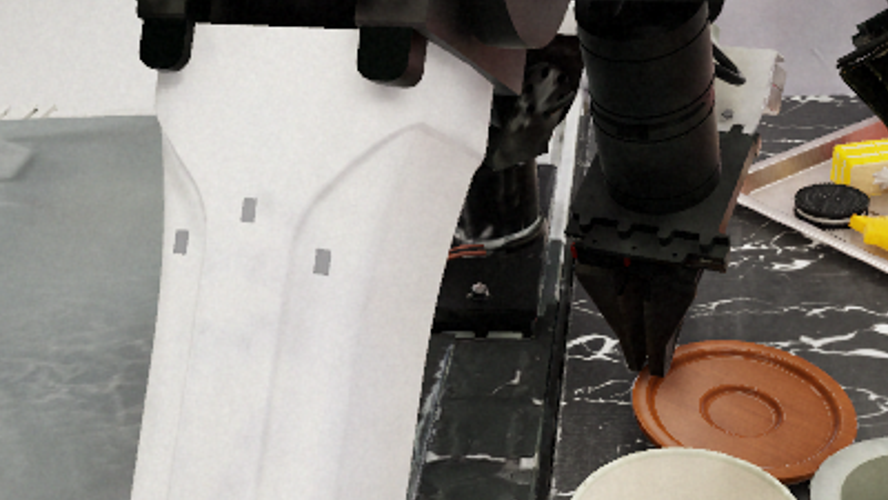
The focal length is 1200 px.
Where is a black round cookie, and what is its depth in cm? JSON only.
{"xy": [835, 207], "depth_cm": 79.3}
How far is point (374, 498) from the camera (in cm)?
25.6
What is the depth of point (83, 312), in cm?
81.5
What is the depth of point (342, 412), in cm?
24.0
